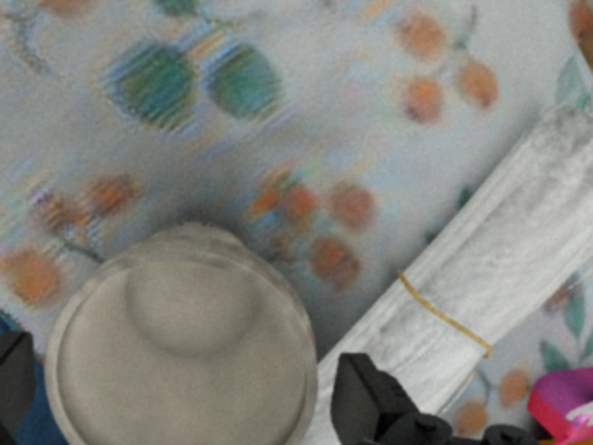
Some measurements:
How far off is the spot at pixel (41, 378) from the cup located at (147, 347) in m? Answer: 0.065m
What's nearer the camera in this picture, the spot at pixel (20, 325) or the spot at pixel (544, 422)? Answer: the spot at pixel (20, 325)
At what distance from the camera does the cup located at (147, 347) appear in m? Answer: 0.205m
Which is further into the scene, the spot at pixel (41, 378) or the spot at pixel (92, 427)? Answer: the spot at pixel (41, 378)
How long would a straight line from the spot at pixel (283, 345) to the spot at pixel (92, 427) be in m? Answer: 0.067m
